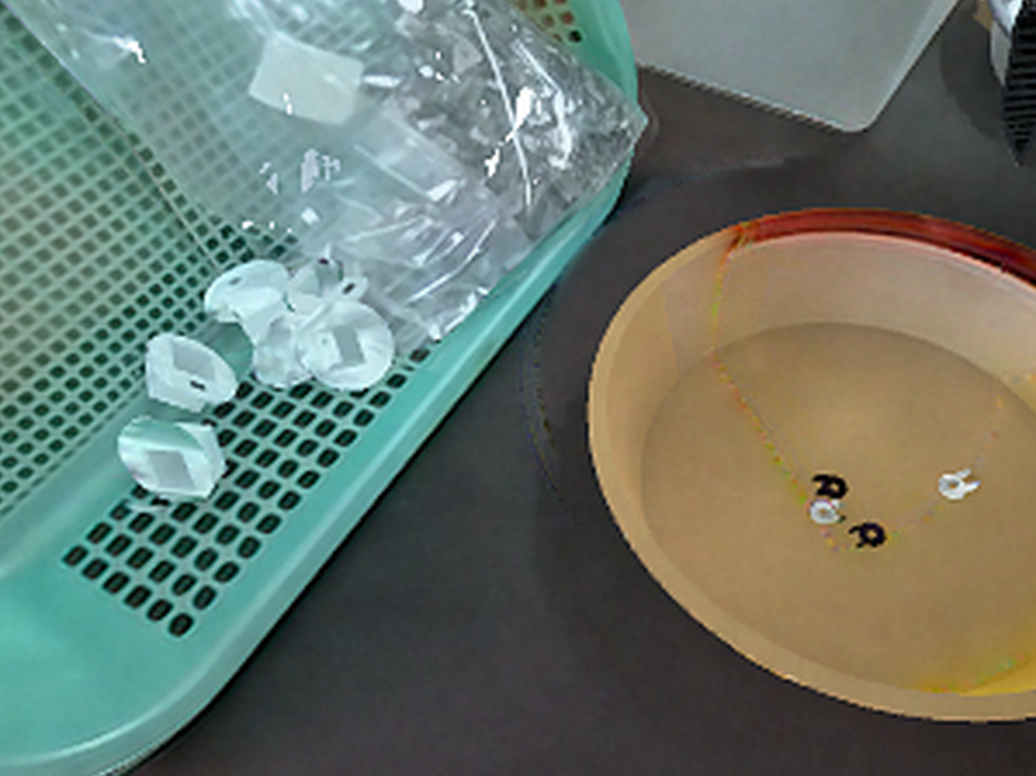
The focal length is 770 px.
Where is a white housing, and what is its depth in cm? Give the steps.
Location: (334, 355)
Edge pixels: (298, 346), (394, 346)
Size in the image = 394 - 298 = 96 px
Real size: about 3.7 cm
Depth = focal length * real size / size in the image = 770 * 3.7 / 96 = 29.7 cm
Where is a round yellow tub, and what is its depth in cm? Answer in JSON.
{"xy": [694, 469], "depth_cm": 30.2}
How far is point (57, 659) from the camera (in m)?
0.25
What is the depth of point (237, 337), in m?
0.34
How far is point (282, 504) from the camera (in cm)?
28.4
